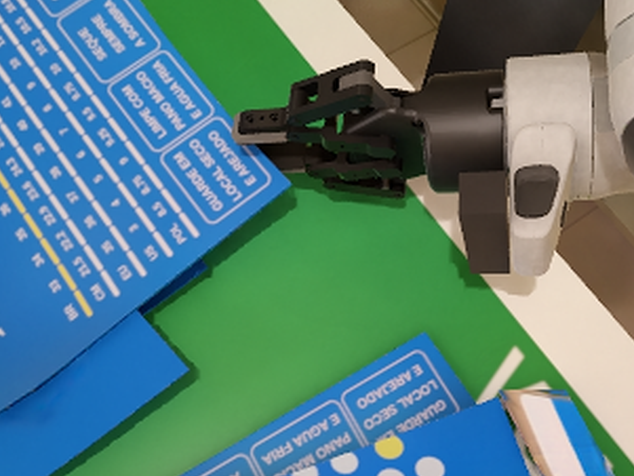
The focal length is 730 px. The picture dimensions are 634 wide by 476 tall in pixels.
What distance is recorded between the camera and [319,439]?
0.478 meters

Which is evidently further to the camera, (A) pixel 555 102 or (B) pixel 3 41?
(B) pixel 3 41

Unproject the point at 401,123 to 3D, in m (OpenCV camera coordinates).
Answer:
(0.050, -0.068, 0.430)

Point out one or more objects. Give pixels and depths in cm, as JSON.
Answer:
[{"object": "flat blue box", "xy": [47, 177], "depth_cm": 51.4}]

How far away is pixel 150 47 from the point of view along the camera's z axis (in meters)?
0.539

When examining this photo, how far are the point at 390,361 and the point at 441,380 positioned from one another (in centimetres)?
3.7

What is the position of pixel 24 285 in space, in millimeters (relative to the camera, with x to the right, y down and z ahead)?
(-196, 32, 494)

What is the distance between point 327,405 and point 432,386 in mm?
73

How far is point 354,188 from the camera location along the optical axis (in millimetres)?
513

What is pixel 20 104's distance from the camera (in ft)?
1.746

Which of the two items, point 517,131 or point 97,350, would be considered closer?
point 517,131

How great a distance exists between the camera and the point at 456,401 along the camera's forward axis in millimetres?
491

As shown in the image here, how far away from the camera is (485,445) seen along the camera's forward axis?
1.511 feet

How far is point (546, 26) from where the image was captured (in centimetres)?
58.6

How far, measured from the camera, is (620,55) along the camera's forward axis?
13.04 inches

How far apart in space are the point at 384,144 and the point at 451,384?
0.174 m

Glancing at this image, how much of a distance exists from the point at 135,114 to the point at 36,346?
0.172 meters

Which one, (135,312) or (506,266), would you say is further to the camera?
(135,312)
